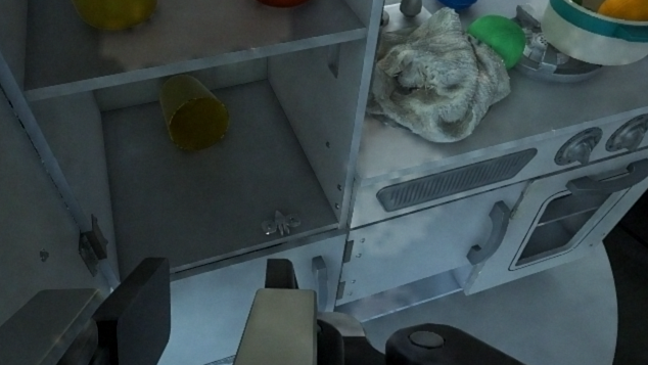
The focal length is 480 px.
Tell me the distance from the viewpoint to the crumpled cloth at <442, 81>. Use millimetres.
Approx. 521 millimetres.
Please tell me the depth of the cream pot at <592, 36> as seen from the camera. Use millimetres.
Approx. 542 millimetres.
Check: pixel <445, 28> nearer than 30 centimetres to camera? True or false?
False.
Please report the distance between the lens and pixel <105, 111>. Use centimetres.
Approx. 63.4 centimetres.
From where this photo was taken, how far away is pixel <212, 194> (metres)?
Approx. 0.553 metres.
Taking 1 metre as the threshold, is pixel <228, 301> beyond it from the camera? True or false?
False.
